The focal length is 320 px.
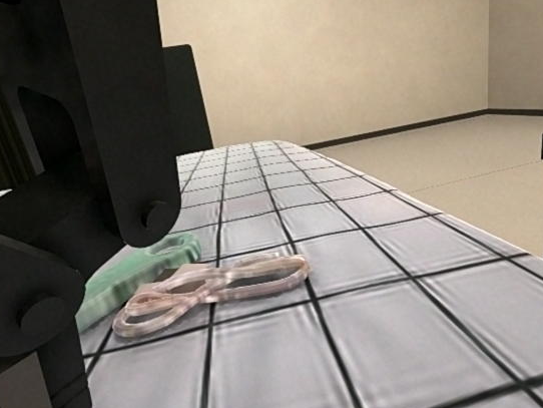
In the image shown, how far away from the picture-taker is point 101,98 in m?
0.039

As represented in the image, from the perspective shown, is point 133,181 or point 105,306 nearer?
point 133,181

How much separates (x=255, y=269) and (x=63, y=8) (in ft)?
0.350

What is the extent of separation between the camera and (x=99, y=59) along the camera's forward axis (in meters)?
0.037

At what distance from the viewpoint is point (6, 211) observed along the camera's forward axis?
0.158ft

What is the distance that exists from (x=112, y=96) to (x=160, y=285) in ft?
0.345

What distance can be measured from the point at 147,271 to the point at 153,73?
117 millimetres

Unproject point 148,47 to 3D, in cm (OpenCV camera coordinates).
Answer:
(-1.6, -2.1, 4.1)

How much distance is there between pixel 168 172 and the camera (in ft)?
0.172

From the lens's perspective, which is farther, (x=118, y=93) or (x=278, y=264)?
(x=278, y=264)

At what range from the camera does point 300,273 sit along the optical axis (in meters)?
0.128

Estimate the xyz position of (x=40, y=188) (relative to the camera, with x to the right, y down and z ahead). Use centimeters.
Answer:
(-3.7, -0.3, 5.1)

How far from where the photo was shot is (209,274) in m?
0.128

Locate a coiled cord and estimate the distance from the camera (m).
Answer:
(179, 293), 0.134 m

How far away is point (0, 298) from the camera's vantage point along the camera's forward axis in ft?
0.125

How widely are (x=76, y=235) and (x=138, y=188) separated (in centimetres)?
1.1

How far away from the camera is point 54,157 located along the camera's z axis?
0.182 ft
